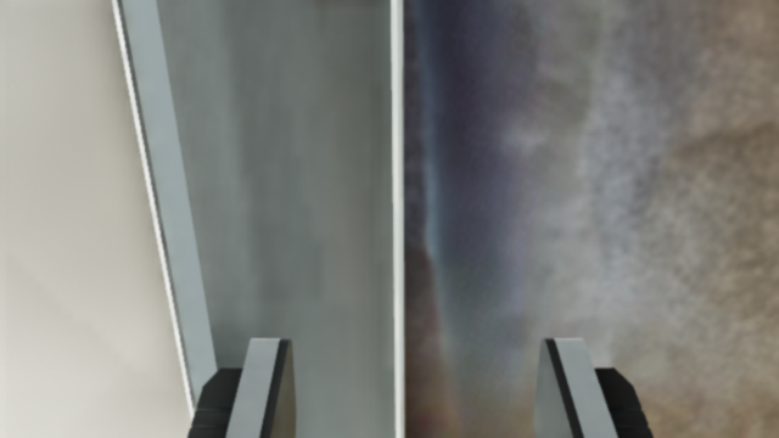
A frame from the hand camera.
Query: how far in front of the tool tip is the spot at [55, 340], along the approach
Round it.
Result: Approximately 10 centimeters
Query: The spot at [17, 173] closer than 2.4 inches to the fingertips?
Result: No
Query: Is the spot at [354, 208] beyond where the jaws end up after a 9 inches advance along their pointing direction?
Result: No
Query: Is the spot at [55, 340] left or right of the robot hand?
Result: Left
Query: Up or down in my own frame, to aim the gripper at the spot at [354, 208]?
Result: Down
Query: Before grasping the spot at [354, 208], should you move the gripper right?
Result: No
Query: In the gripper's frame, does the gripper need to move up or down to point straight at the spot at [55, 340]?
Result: Down
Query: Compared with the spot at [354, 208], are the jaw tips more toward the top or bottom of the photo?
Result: Bottom
